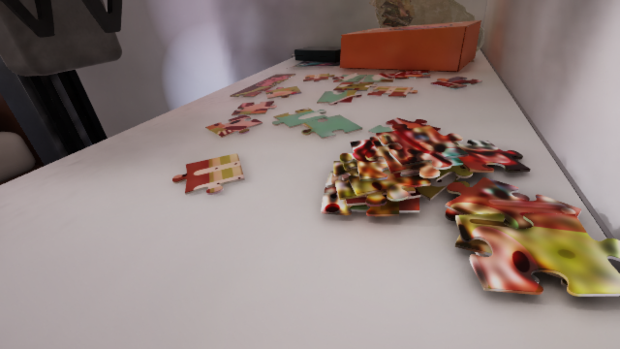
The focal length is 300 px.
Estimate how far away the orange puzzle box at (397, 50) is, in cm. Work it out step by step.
Real span ≈ 23.8 cm
Edges: (340, 55), (476, 45)
Apparent span = sqrt((476 - 340)^2 + (55 - 45)^2) = 136 px
Depth = focal length * real span / apparent span = 300 * 23.8 / 136 = 52.5 cm
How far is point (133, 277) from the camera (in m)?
0.155
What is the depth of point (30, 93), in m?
0.564
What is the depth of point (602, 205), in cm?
16.0
